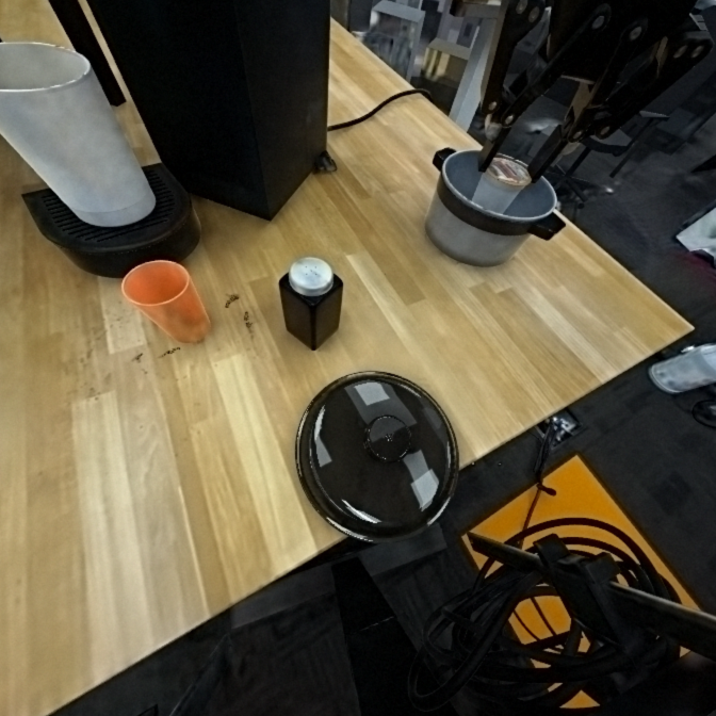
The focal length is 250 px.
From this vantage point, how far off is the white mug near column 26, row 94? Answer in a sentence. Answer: From where the picture was taken, the white mug near column 26, row 94 is about 15.1 cm away.
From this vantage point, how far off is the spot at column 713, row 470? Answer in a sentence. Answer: From where the picture was taken, the spot at column 713, row 470 is about 106.8 cm away.
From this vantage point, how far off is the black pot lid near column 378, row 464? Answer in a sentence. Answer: From where the picture was taken, the black pot lid near column 378, row 464 is about 16.7 cm away.
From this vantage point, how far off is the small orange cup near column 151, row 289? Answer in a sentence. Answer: From where the picture was taken, the small orange cup near column 151, row 289 is about 18.9 cm away.
